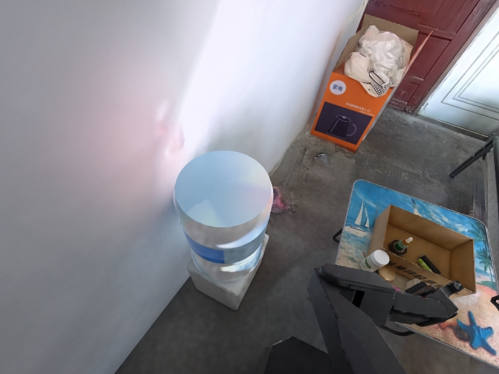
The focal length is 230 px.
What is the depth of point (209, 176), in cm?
62.0
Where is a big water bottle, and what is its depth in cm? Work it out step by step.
Position in the image: (235, 218)
Opposite edges: (182, 229), (273, 199)
Size in the image = √((273 − 182)² + (229 − 199)²) = 96 px
True size ≈ 25.1 cm
Distance from the camera = focal length × true size / size in the image = 230 × 25.1 / 96 = 60.1 cm
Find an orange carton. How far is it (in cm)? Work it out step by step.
Position in the image: (361, 81)
Opposite edges: (337, 60), (392, 94)
Size in the image = √((392 − 337)² + (94 − 60)²) = 65 px
True size ≈ 42.7 cm
Distance from the camera = focal length × true size / size in the image = 230 × 42.7 / 65 = 151.1 cm
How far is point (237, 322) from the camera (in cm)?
112.5
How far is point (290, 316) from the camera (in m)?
1.15
